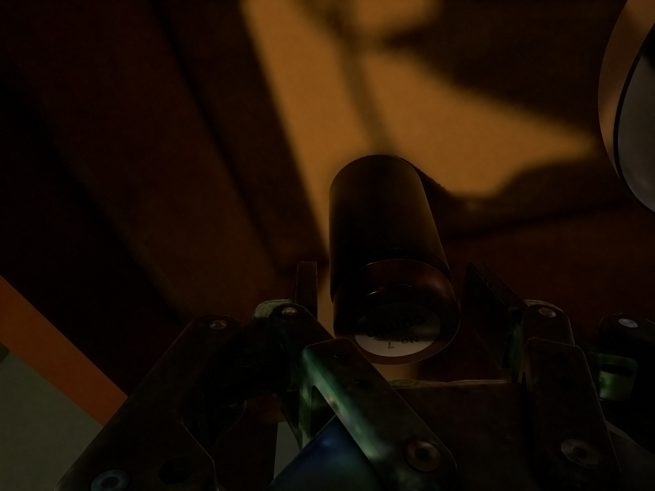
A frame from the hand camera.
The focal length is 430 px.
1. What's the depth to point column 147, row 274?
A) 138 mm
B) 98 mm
A)
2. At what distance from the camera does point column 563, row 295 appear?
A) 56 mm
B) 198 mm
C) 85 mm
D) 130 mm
B)
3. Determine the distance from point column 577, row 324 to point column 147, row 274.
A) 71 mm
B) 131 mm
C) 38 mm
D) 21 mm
B)
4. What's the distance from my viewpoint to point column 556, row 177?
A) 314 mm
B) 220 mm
B)
